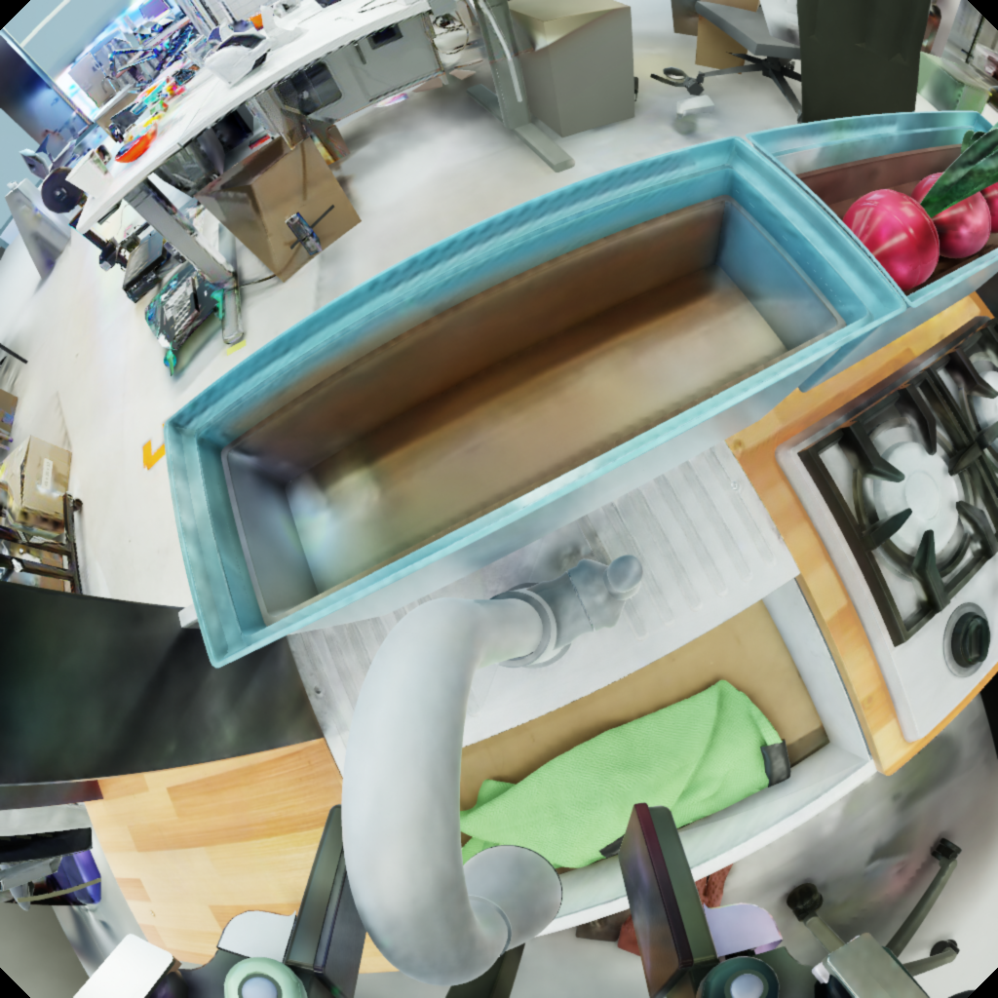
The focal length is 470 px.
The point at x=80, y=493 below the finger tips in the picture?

no

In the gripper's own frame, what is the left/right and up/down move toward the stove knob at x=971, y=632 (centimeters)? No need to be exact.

right by 30, then down by 4

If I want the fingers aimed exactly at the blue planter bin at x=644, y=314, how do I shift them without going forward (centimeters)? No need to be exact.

right by 6, then up by 12

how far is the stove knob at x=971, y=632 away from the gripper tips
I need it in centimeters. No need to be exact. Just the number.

31

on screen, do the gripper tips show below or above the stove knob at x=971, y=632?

below

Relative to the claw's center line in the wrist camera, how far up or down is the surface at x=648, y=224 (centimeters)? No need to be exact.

up by 15

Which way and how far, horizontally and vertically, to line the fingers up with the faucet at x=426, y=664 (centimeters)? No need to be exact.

left by 1, then up by 4

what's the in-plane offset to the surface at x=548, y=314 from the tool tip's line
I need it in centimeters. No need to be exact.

right by 2, then up by 12

